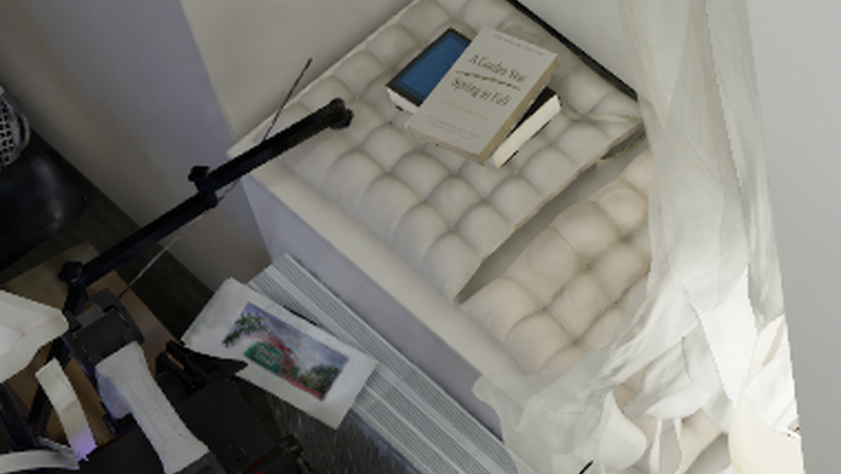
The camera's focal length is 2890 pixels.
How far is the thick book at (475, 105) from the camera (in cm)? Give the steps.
Real size ≈ 20.8 cm
Edge pixels: (442, 148), (525, 42)
Size in pixels = sqrt((525 - 442)^2 + (148 - 42)^2) = 135 px
Distance = focal length * real size / size in pixels = 2890 * 20.8 / 135 = 445.3 cm
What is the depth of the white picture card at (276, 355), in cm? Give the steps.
Real size ≈ 12.7 cm
Edge pixels: (259, 387), (299, 314)
Size in pixels = sqrt((299 - 259)^2 + (387 - 314)^2) = 83 px
Distance = focal length * real size / size in pixels = 2890 * 12.7 / 83 = 442.2 cm
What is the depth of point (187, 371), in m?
4.296
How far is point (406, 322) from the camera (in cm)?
425.5
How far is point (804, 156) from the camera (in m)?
2.812
